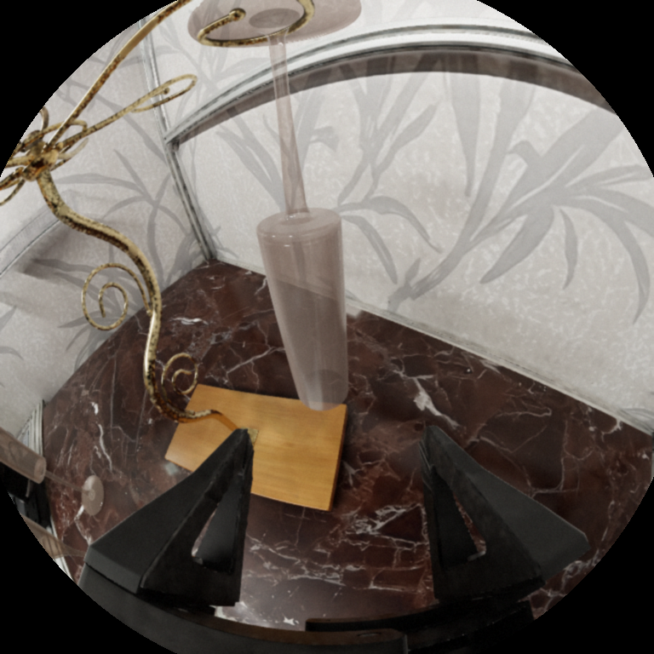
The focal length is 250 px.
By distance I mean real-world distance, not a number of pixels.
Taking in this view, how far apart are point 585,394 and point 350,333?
0.409 meters

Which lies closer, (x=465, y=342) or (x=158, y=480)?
(x=158, y=480)

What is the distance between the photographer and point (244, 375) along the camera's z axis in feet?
1.113

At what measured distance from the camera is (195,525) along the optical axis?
0.143 ft

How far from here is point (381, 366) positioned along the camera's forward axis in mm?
318

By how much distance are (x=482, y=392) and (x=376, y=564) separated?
9.09 inches

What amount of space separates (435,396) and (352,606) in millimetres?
256

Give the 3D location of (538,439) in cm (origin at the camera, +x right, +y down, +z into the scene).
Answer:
(25.3, 13.5, 19.8)

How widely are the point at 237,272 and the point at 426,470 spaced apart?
0.576 m

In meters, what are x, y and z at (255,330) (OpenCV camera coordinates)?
(-0.119, 0.006, 0.404)

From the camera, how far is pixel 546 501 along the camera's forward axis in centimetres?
14.4

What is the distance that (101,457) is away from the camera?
247 mm

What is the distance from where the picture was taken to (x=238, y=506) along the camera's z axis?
7.4cm

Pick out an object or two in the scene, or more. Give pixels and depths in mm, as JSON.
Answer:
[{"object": "clear wine glass", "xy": [318, 328], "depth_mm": 130}, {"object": "wine glass rack", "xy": [283, 470], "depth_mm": 219}]

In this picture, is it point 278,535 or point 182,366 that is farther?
point 182,366

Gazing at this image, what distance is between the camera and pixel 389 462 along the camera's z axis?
0.228 metres

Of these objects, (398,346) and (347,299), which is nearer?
(398,346)

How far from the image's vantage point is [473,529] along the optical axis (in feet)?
0.510
